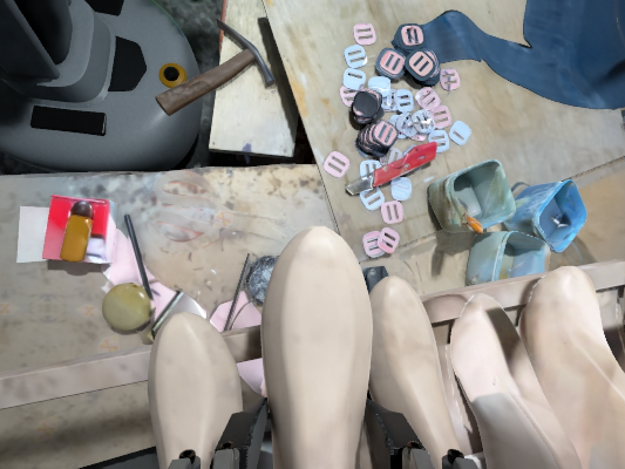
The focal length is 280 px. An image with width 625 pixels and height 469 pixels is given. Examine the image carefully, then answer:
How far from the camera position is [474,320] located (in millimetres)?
239

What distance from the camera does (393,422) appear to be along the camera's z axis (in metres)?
0.125

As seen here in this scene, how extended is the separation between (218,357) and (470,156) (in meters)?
0.575

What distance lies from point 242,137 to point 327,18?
27.7 centimetres

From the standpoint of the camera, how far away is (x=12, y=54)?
564mm

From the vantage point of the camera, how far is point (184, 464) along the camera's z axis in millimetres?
85

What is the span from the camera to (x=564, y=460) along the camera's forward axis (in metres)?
0.191

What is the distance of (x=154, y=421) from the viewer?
0.185m

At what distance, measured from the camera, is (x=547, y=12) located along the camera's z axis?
596 mm

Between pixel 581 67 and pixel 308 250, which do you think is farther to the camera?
pixel 581 67

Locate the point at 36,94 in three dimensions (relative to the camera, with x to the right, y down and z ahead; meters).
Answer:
(-0.682, -0.347, 0.677)

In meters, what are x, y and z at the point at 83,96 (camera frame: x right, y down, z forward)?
(-0.578, -0.348, 0.694)

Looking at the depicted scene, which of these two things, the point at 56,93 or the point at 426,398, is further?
the point at 56,93

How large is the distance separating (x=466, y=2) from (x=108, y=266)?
0.834 metres

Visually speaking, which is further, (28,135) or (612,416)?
(28,135)

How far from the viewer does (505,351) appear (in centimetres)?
23.1

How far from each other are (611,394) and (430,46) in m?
0.592
